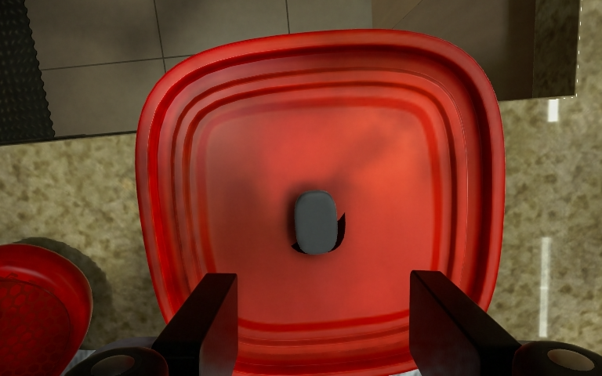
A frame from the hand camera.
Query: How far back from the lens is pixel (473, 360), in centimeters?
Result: about 5.6 centimetres
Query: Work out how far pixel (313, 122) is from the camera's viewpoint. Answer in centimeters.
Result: about 16.0 centimetres
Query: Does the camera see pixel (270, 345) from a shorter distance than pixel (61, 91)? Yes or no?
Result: yes
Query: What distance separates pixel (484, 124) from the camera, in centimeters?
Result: about 15.9 centimetres
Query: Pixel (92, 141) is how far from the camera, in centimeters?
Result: about 21.7 centimetres
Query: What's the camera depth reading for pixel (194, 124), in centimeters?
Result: about 15.8 centimetres
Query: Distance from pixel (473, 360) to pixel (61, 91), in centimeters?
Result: about 123.4 centimetres
